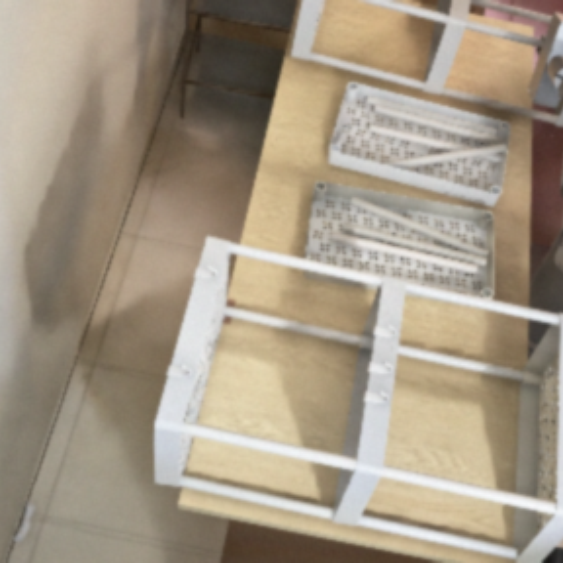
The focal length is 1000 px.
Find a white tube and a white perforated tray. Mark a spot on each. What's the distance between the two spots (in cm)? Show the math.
White tube: at (444, 239), depth ≈ 179.6 cm
White perforated tray: at (456, 214), depth ≈ 183.6 cm
Offset in the image plane ≈ 5.6 cm
Depth offset = 183.6 - 179.6 = 4.0 cm
Distance = sqrt(offset in the image plane^2 + depth offset^2) = sqrt(5.6^2 + 4.0^2) = 6.9 cm
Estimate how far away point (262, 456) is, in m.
1.525
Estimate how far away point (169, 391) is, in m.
1.349
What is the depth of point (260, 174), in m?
1.850
